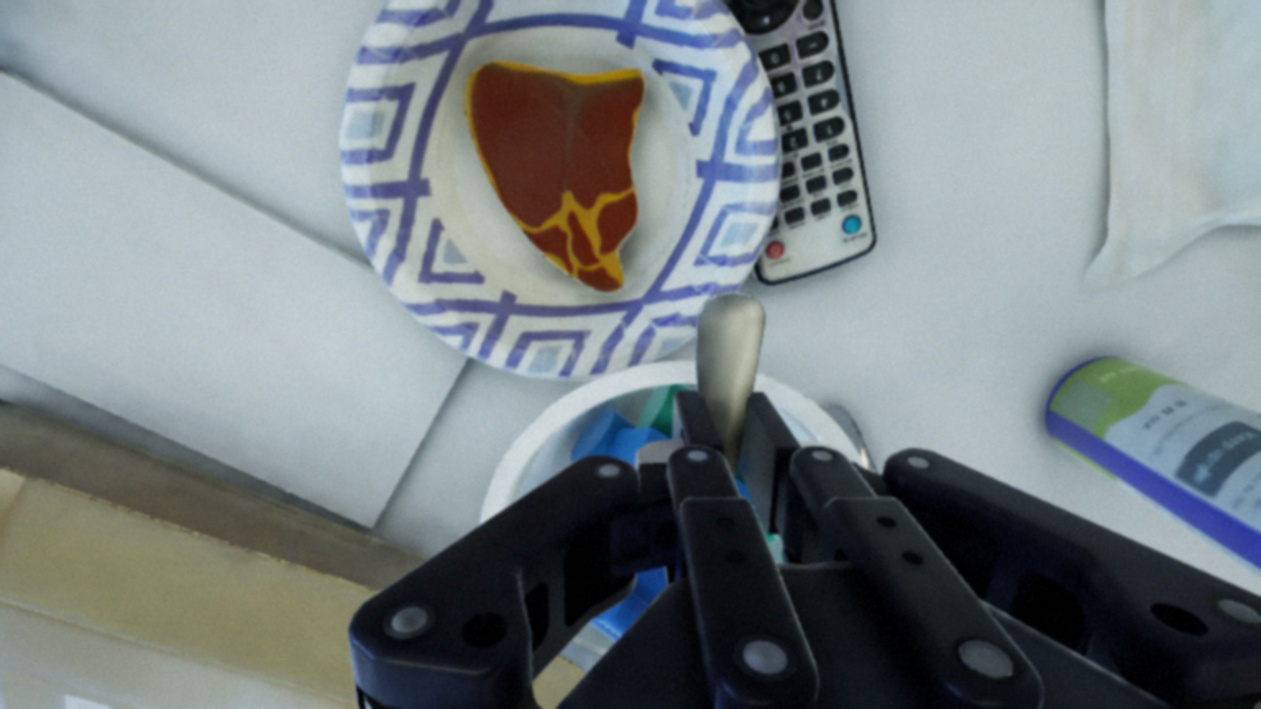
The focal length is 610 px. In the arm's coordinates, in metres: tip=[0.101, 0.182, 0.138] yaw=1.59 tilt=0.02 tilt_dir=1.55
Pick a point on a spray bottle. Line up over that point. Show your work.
Spray bottle: pixel (1132, 442)
Going straight down, the gripper lands at: (694, 368)
Offset right in the picture ≈ 0.180 m
Offset up in the picture ≈ -0.036 m
Picture right, in the arm's axes = (cos(yaw), sin(yaw)) = (cos(1.59), sin(1.59)) = (-0.019, 1.000)
Picture up, in the arm's axes = (-sin(yaw), cos(yaw)) = (-1.000, -0.019)
Move = offset right × picture right + offset up × picture up = 0.180 × (-0.019, 1.000) + (-0.036) × (-1.000, -0.019) = (0.033, 0.181) m
Target = tip + move = (0.101, 0.182) + (0.033, 0.181) = (0.134, 0.363) m
Length of the move = √(0.033² + 0.181²) = 0.184 m
Lined up before the move (within 0.02 m)? 0.184 ≥ 0.02, so no
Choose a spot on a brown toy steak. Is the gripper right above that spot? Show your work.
Brown toy steak: pixel (586, 132)
Going straight down, the gripper lands at: (694, 368)
Offset right in the picture ≈ -0.037 m
Offset up in the picture ≈ 0.077 m
Picture right, in the arm's axes = (cos(yaw), sin(yaw)) = (cos(1.59), sin(1.59)) = (-0.019, 1.000)
Picture up, in the arm's axes = (-sin(yaw), cos(yaw)) = (-1.000, -0.019)
Move = offset right × picture right + offset up × picture up = -0.037 × (-0.019, 1.000) + 0.077 × (-1.000, -0.019) = (-0.076, -0.038) m
Target = tip + move = (0.101, 0.182) + (-0.076, -0.038) = (0.025, 0.144) m
Length of the move = √((-0.076)² + (-0.038)²) = 0.085 m
Lined up (within 0.02 m)? 0.085 ≥ 0.02, so no
